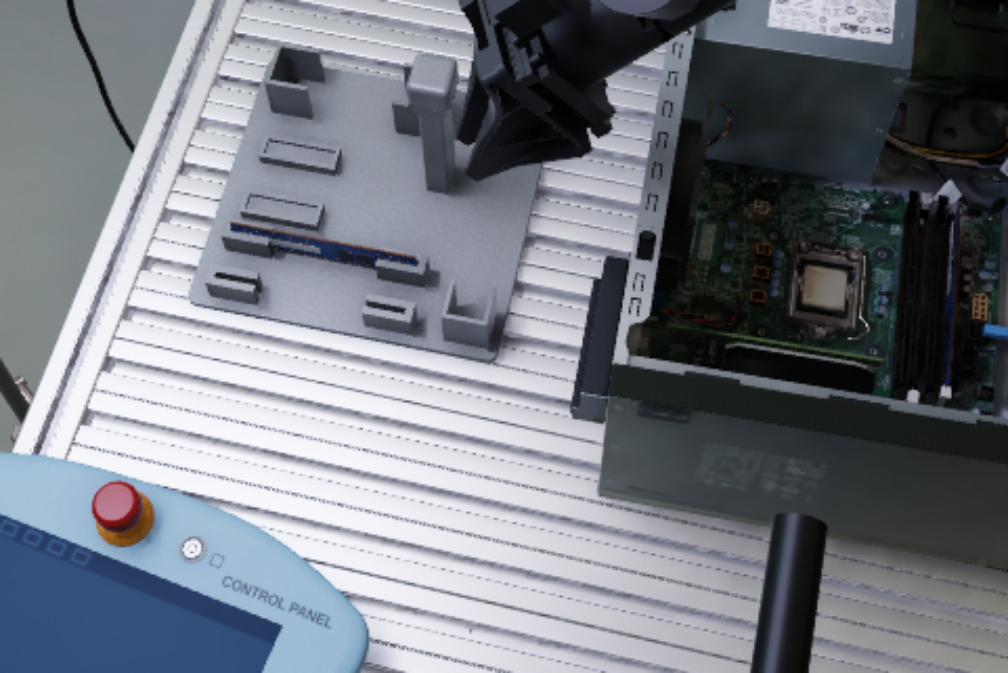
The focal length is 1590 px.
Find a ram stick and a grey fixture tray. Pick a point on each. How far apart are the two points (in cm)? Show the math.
Ram stick: pixel (307, 248), depth ≈ 111.1 cm
Grey fixture tray: pixel (348, 181), depth ≈ 115.6 cm
Offset in the image plane ≈ 5.3 cm
Depth offset = 115.6 - 111.1 = 4.5 cm
Straight-line distance = √(offset in the image plane² + depth offset²) = √(5.3² + 4.5²) = 7.0 cm
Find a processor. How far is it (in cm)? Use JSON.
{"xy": [824, 288], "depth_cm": 108.6}
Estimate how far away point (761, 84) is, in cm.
106.3
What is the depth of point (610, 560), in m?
1.021
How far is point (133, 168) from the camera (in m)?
1.171
